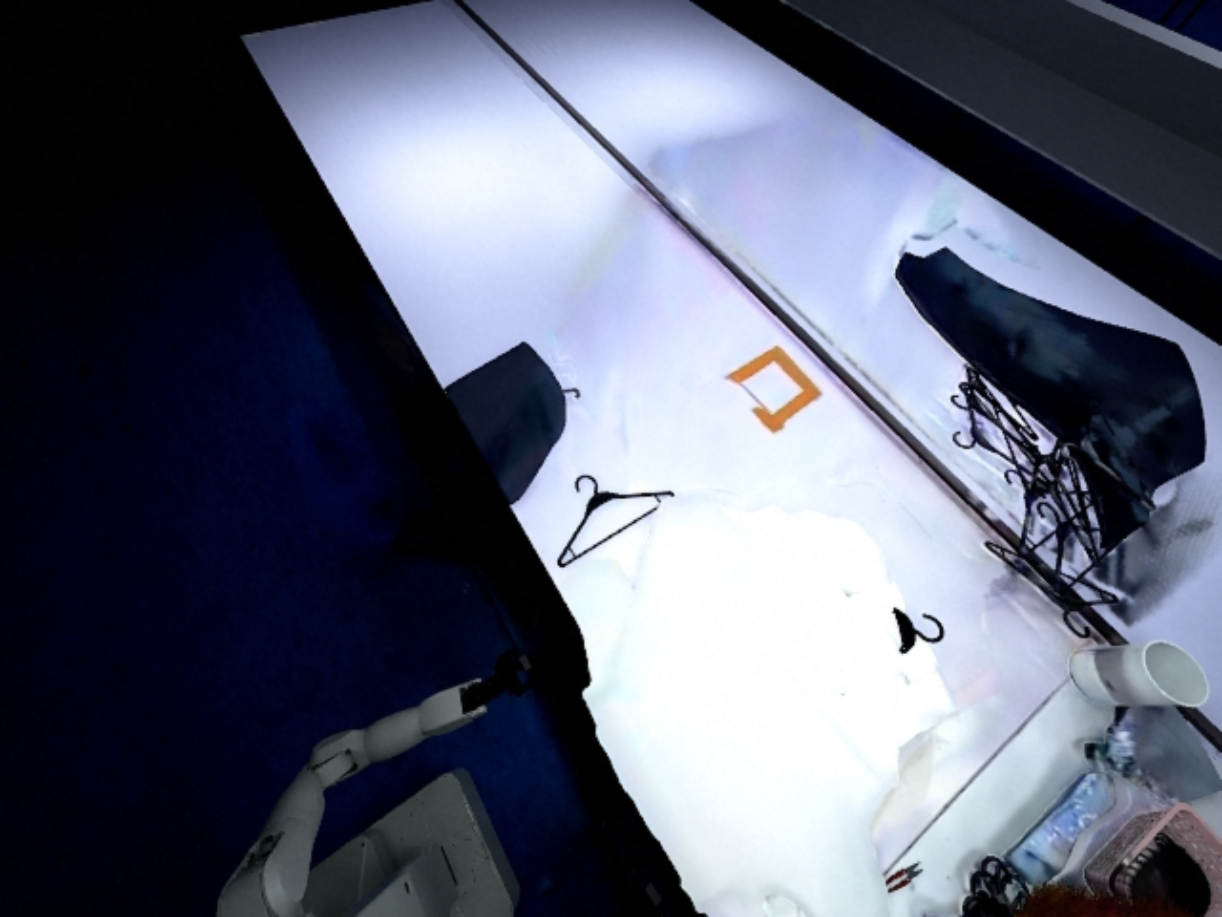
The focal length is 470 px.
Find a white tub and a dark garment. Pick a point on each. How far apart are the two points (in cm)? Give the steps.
White tub: at (1093, 673), depth ≈ 127.5 cm
Dark garment: at (527, 421), depth ≈ 158.7 cm
Offset across the image ≈ 174.8 cm
Depth offset = 158.7 - 127.5 = 31.2 cm
Straight-line distance = √(offset across the image² + depth offset²) = √(174.8² + 31.2²) = 177.6 cm
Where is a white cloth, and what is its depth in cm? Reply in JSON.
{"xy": [814, 543], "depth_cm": 137.2}
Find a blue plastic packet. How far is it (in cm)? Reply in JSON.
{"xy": [1093, 799], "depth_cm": 117.3}
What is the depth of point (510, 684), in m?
1.42
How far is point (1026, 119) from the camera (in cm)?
28.6
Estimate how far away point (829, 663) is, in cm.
117.6
